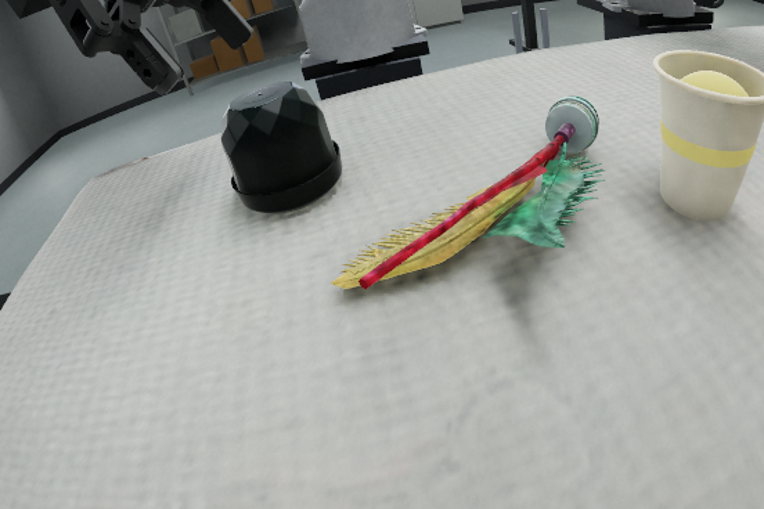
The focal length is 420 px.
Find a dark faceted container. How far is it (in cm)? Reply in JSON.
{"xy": [280, 139], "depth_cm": 25.2}
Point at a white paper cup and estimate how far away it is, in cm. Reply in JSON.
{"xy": [710, 127], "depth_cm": 13.6}
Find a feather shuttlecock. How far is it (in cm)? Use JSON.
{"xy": [458, 228], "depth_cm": 20.6}
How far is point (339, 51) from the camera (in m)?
0.521
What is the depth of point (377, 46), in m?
0.509
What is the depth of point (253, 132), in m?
0.250
